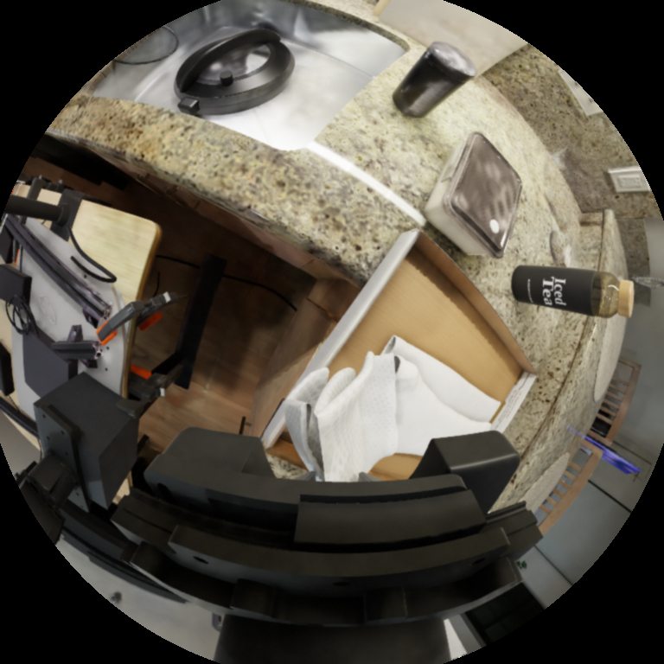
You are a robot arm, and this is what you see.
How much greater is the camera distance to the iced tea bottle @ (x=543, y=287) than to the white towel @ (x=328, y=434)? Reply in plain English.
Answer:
Around 17.4 cm, I think.
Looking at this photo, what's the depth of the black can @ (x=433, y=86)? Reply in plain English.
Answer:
Approximately 16.7 cm.
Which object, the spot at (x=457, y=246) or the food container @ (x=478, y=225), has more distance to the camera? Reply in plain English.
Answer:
I'd go with the spot at (x=457, y=246).
